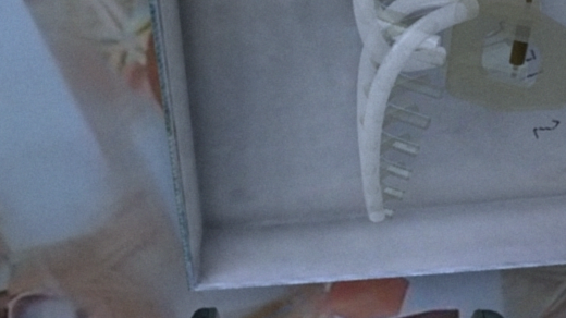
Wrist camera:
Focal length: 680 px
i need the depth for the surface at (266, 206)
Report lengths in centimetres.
about 22.4 cm

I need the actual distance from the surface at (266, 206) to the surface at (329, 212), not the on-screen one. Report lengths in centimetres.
about 2.2 cm

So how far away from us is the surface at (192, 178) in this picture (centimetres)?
about 20.6 cm

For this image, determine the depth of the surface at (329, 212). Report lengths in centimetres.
about 22.9 cm

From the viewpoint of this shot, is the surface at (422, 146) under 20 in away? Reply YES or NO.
YES

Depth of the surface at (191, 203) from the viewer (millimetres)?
about 202 mm

